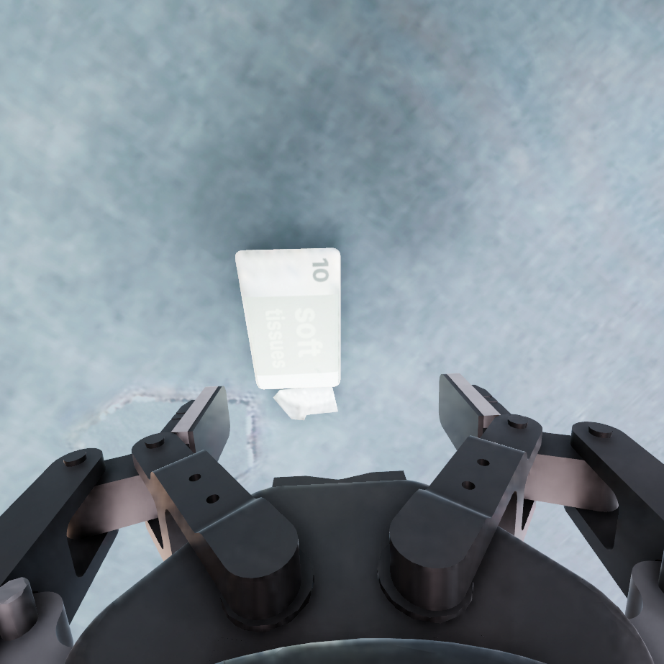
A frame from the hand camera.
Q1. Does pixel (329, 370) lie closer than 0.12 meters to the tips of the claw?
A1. yes

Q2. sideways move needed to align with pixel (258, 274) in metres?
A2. About 0.037 meters left, I think.

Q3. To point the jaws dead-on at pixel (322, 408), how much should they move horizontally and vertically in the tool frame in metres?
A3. Translate 0.004 meters left and 0.038 meters down.

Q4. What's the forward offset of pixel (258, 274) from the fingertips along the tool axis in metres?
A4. Looks like 0.051 meters.

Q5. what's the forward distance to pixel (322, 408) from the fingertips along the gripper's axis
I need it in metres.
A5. Around 0.064 meters to go.

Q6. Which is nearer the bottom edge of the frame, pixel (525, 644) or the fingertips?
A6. Pixel (525, 644) is nearer the bottom of the frame than the fingertips.

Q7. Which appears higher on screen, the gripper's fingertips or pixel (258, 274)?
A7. In the picture, pixel (258, 274) appears higher than the gripper's fingertips.

